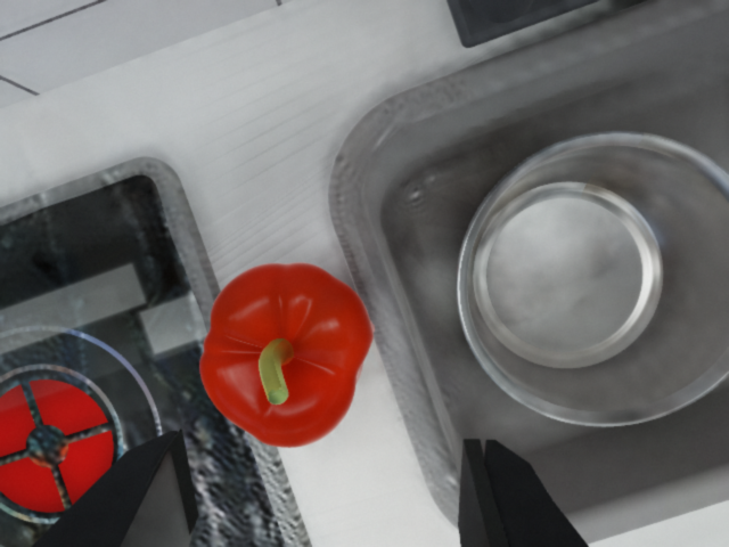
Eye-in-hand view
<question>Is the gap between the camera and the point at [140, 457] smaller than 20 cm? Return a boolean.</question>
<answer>True</answer>
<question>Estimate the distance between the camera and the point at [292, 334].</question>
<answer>About 13.1 cm</answer>
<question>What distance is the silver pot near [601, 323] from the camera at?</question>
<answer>About 23.5 cm</answer>
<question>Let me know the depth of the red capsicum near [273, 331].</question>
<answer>About 13.1 cm</answer>
